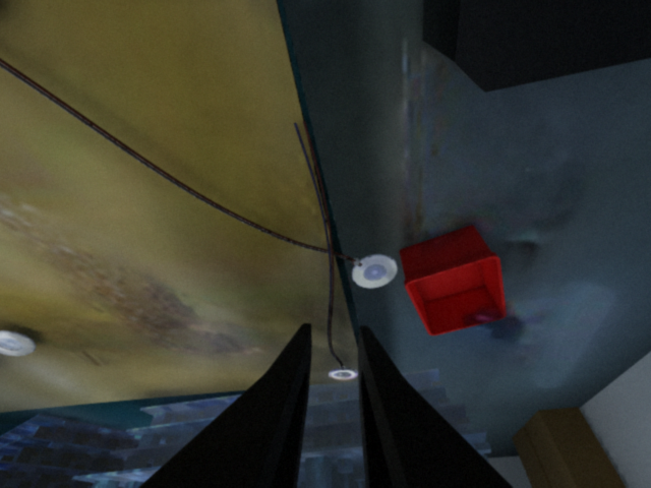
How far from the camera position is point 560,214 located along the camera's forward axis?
40.22 inches

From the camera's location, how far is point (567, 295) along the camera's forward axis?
4.486 ft

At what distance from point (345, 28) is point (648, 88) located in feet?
2.665

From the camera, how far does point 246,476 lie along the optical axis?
4.3cm

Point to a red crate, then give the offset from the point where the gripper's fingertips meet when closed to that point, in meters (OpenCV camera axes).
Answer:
(451, 302), offset (0.583, 0.236, 1.208)

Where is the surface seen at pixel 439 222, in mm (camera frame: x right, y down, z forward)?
(424, -80, 1041)

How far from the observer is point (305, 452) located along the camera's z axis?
0.114 metres

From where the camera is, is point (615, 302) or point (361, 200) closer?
point (361, 200)

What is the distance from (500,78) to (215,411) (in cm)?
63.9

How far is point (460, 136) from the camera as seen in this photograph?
2.696 feet

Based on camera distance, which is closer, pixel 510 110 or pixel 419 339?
pixel 510 110

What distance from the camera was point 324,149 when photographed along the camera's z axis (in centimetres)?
84.6

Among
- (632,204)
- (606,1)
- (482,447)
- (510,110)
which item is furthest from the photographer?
(632,204)

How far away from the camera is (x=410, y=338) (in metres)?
1.631

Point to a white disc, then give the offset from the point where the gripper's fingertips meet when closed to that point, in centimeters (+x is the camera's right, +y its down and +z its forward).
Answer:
[341,375], offset (0.5, 3.7, 4.8)

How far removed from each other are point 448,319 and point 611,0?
1.109m

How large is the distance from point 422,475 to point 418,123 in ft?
2.868

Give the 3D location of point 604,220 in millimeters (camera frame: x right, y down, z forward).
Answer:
(1040, -89, 1044)

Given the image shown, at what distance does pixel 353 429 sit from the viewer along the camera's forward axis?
140 mm
